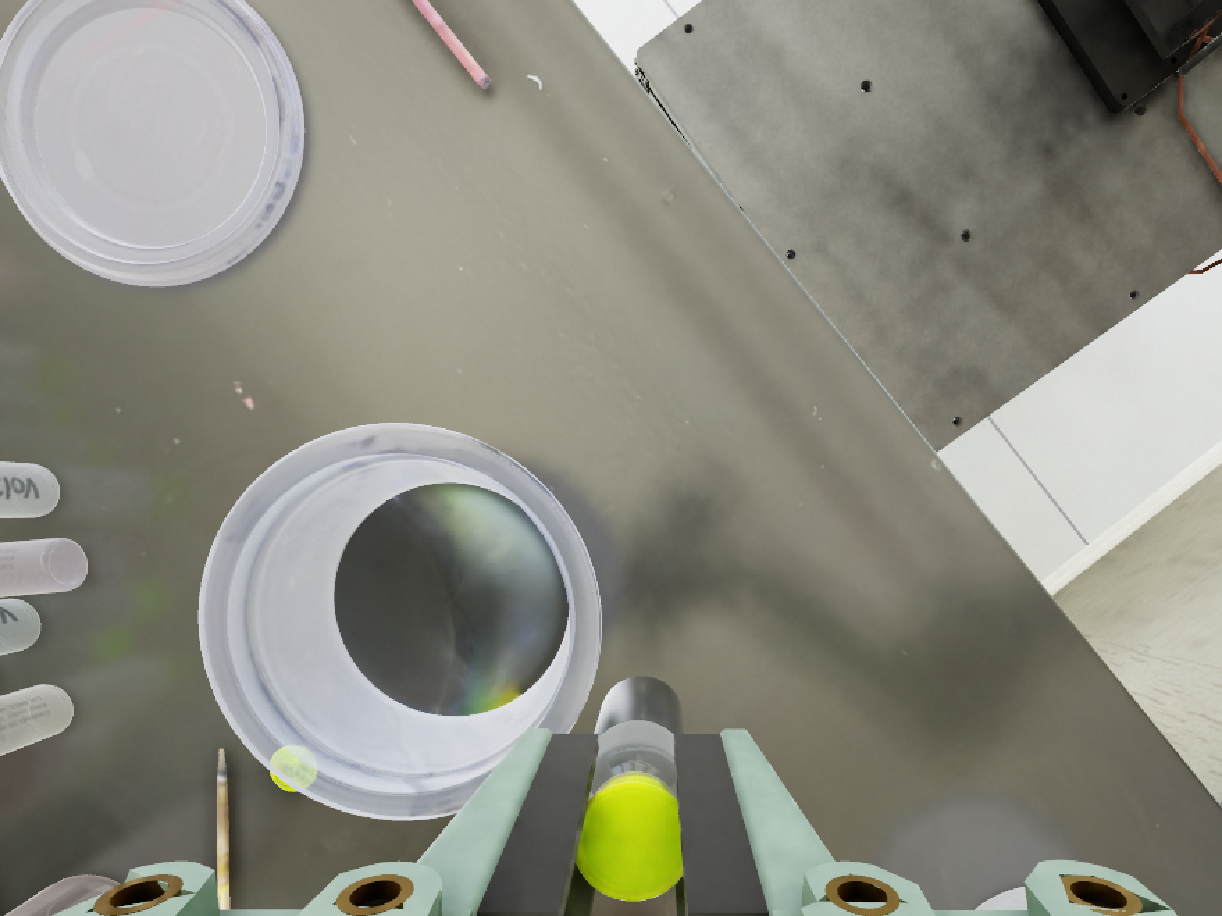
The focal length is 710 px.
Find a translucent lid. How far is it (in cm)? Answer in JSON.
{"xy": [178, 135], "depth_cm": 22.9}
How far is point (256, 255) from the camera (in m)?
0.233
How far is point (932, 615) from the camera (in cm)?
24.1
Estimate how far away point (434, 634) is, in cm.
23.2
